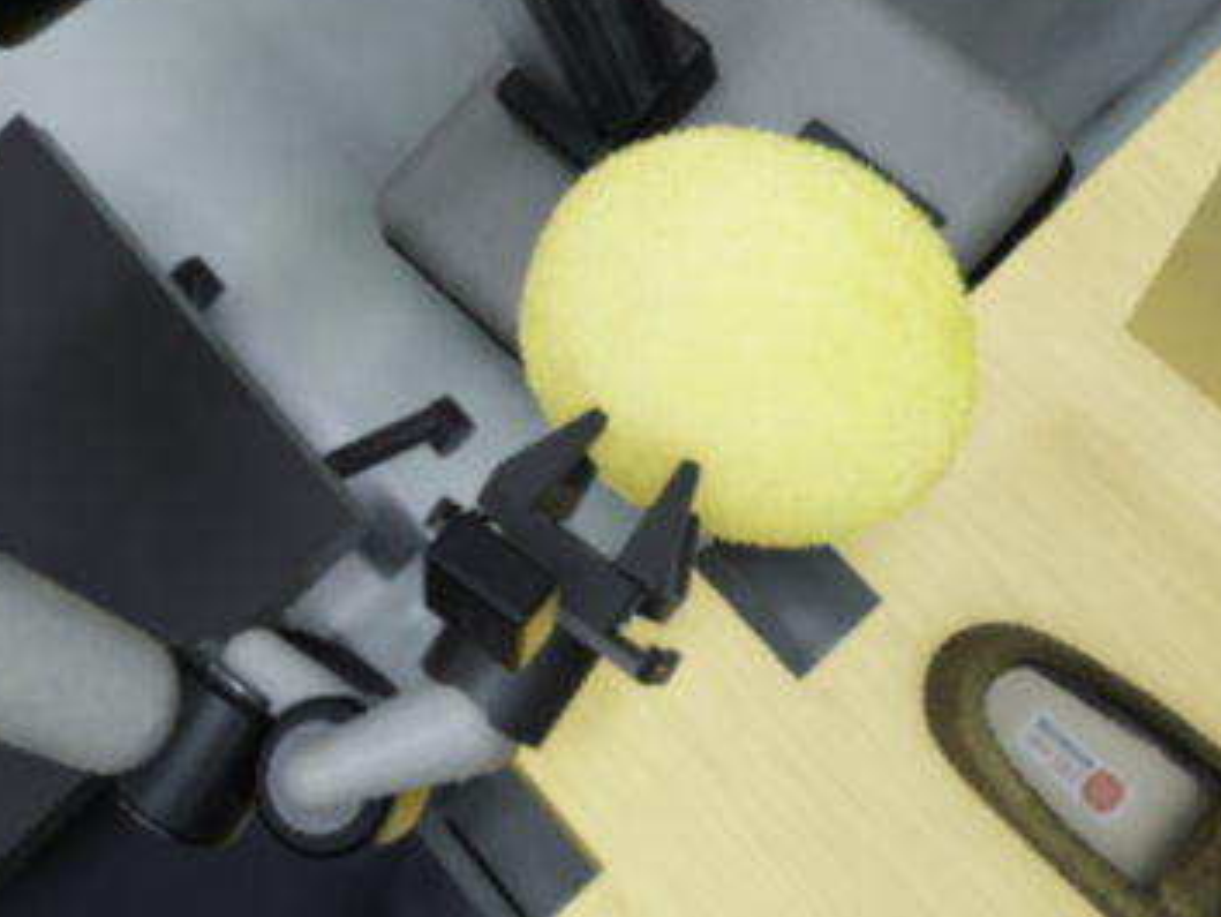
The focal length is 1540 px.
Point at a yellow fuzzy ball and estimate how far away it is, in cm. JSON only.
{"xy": [797, 351], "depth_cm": 55.4}
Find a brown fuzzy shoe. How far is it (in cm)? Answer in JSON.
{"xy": [1139, 846], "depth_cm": 67.6}
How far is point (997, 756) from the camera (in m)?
0.65
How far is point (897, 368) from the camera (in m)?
0.56
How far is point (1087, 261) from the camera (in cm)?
77.1
